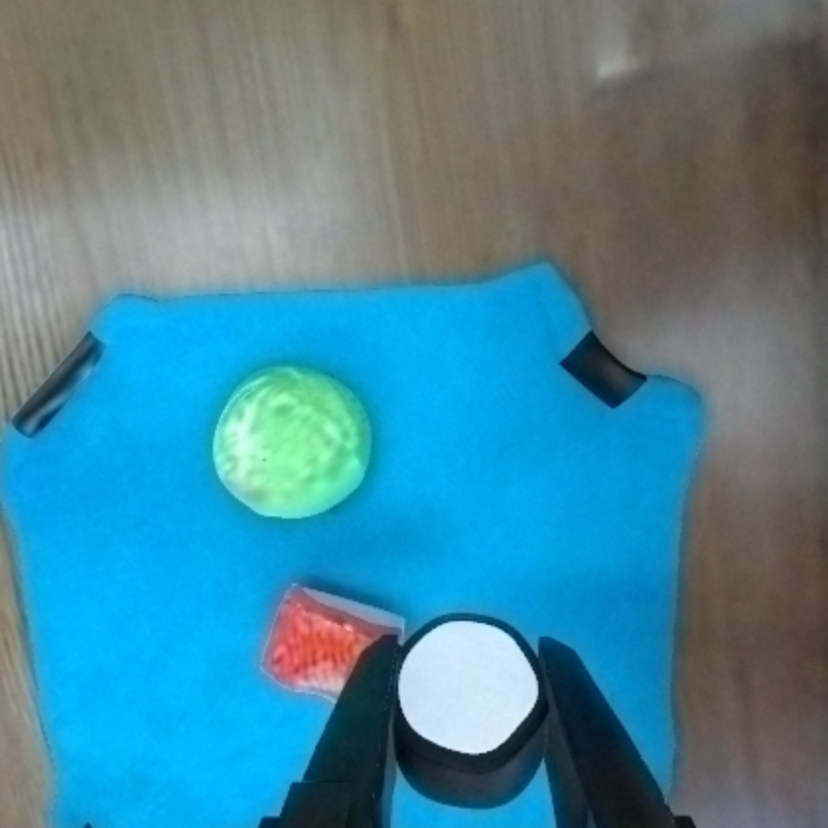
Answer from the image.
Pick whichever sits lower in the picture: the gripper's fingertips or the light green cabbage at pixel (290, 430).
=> The gripper's fingertips
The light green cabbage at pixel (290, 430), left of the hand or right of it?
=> Left
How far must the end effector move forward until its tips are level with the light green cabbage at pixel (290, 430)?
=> 3.0 cm
